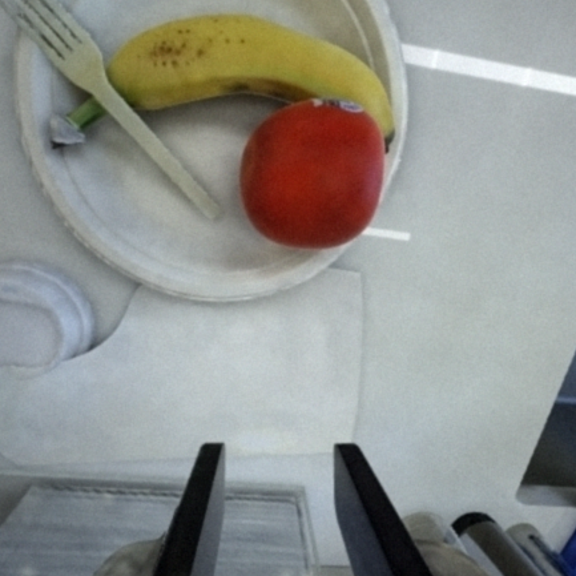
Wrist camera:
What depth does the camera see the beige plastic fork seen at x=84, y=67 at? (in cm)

Estimated at 10.9 centimeters.

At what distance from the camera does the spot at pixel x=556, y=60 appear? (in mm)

172 millimeters or so.

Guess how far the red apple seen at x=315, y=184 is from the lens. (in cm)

Depth: 10.2 centimeters.

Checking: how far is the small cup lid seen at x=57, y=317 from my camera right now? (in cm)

15.5 centimeters or so.

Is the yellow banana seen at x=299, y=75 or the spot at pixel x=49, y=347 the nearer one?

It's the yellow banana seen at x=299, y=75.

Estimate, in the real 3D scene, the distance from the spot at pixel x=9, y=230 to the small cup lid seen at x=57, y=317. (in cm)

Looks like 7.0 centimeters.

